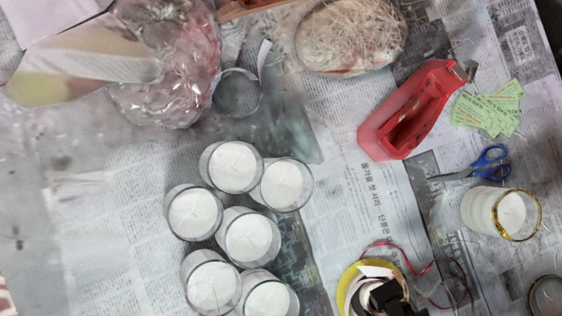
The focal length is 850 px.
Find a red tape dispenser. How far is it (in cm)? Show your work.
Pixel: (404, 111)
Endpoints: (368, 155), (459, 65)
Size in pixels = √((459 − 368)² + (155 − 65)²) = 128 px
True size ≈ 20.5 cm
Distance = focal length × true size / size in pixels = 850 × 20.5 / 128 = 136.1 cm
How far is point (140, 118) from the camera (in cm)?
129.4
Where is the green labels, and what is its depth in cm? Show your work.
Pixel: (470, 105)
Endpoints: (454, 103), (494, 117)
Size in pixels = √((494 − 454)² + (117 − 103)²) = 42 px
True size ≈ 7.4 cm
Distance = focal length × true size / size in pixels = 850 × 7.4 / 42 = 149.8 cm
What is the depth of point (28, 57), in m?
1.259
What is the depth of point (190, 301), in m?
1.212
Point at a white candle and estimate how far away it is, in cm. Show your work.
Pixel: (240, 161)
Endpoints: (225, 140), (238, 195)
Size in pixels = √((238 − 225)² + (195 − 140)²) = 57 px
True size ≈ 8.0 cm
Distance = focal length × true size / size in pixels = 850 × 8.0 / 57 = 119.3 cm
